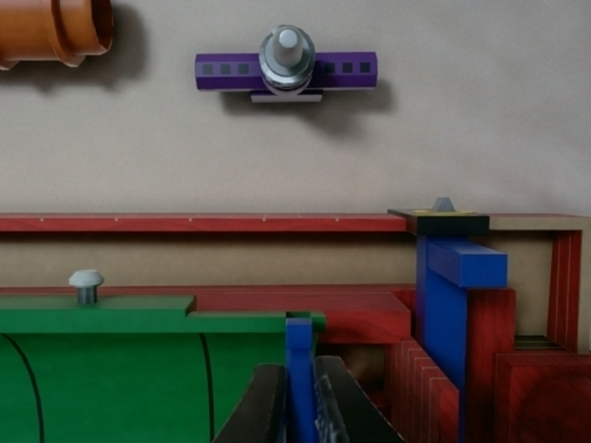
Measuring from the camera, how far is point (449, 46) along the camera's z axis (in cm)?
25.3

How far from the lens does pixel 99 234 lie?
0.238 metres

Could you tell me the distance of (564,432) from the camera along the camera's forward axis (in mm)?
187

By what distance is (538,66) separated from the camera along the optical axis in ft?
0.834

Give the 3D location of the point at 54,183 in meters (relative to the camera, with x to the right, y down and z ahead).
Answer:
(-0.108, -0.017, 0.252)

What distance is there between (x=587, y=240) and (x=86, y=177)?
0.703ft

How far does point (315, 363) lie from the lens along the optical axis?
0.383ft

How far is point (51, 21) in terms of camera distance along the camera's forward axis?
209mm

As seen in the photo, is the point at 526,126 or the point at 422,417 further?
the point at 526,126

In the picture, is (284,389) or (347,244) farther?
(347,244)

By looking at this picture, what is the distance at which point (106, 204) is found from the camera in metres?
0.253

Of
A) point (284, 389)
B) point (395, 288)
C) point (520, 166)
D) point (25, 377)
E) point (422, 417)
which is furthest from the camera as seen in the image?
point (520, 166)

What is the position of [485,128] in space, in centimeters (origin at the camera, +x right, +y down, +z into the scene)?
(8.6, -4.2, 25.6)

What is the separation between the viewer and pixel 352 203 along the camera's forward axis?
25.6 centimetres

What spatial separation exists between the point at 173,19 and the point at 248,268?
0.375 feet

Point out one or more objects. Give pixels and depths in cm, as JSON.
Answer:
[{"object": "purple bar", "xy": [290, 71], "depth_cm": 19.7}]

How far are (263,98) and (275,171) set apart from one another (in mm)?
33

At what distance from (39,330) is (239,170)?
128 millimetres
